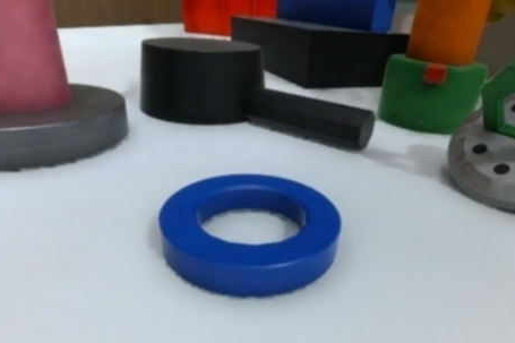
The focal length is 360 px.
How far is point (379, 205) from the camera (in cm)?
9.8
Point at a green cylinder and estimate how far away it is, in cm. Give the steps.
Location: (453, 94)
Opposite edges: (381, 89), (478, 100)
Size in pixels = sqrt((478 - 381)**2 + (100 - 89)**2) = 98 px
Actual size ~ 4.2 cm
Depth = focal length * actual size / size in pixels = 360 * 4.2 / 98 = 15.4 cm
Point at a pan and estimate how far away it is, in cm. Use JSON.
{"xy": [206, 77], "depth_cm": 14.1}
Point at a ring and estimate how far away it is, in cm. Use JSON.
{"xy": [205, 268], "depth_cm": 6.2}
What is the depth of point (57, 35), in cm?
11.3
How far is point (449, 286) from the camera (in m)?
0.070
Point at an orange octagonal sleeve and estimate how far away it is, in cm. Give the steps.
Location: (453, 37)
Opposite edges: (413, 19), (480, 34)
Size in pixels = sqrt((480 - 413)**2 + (34 - 19)**2) = 69 px
Actual size ~ 2.8 cm
Depth = focal length * actual size / size in pixels = 360 * 2.8 / 69 = 14.6 cm
